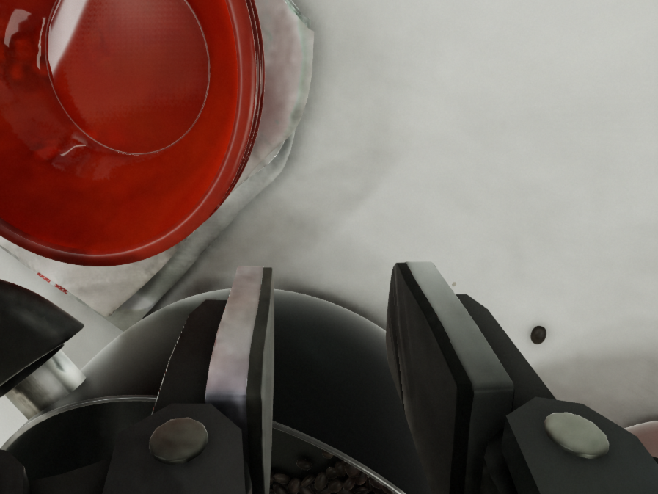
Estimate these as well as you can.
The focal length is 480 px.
Q: For the next grasp on pixel (28, 81), shift left or shift right?
A: Left.
Q: Compute the x-y correction (end-effector frame, no approach) needed to point the gripper at pixel (87, 120). Roughly is fine.
A: Left by 4 in, up by 0 in.
Q: is it lined up with pixel (186, 206) within 1 in or not
(yes/no)
A: No.
